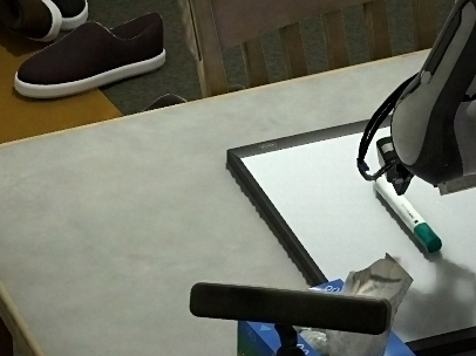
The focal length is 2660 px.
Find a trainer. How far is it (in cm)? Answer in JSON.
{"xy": [131, 48], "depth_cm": 465.2}
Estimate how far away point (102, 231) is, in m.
2.952
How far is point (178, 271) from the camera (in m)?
2.888
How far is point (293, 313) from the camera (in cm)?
227.1
